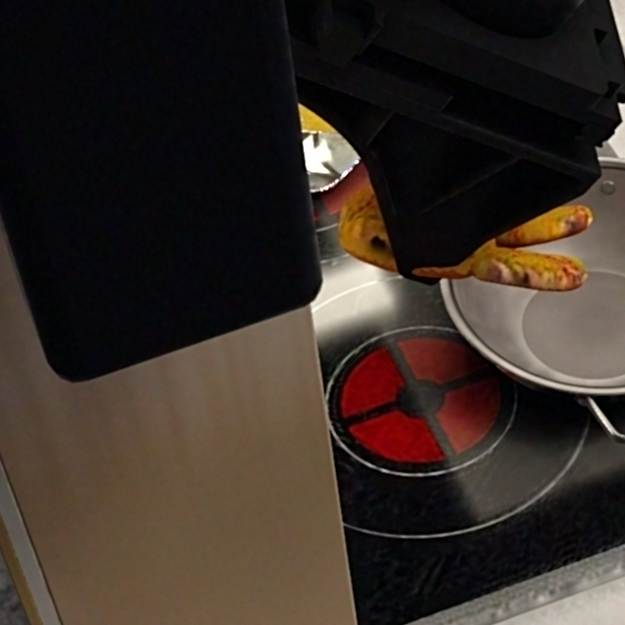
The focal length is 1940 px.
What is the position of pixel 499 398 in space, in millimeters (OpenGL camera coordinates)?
(59, -27, -616)

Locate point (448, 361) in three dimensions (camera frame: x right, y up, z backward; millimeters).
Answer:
(44, -16, -628)

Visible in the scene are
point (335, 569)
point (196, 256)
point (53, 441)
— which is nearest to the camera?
point (196, 256)

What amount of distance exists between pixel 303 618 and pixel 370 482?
105 millimetres

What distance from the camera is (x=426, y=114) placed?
1.606 ft

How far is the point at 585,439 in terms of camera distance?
0.602 meters

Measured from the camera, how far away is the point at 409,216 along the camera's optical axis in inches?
21.57

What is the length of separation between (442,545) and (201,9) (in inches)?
12.43

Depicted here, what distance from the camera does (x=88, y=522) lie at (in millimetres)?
445

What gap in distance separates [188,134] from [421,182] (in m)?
0.233

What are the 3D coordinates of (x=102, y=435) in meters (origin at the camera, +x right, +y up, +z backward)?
(-0.046, -0.027, -0.424)

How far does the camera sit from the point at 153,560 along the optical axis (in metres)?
0.462

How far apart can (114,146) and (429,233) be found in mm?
257

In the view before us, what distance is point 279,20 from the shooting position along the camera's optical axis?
0.988 feet

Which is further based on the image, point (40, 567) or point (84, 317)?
point (40, 567)

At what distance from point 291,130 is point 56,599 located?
185mm

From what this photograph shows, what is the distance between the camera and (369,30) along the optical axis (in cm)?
46.0

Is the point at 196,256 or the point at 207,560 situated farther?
the point at 207,560

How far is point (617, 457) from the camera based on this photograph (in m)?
0.596

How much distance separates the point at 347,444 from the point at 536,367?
66 millimetres

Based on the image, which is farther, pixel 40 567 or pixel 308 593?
pixel 308 593

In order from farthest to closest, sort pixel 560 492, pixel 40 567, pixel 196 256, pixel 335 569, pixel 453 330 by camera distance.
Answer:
pixel 453 330 > pixel 560 492 > pixel 335 569 > pixel 40 567 > pixel 196 256

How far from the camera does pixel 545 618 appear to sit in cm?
56.6
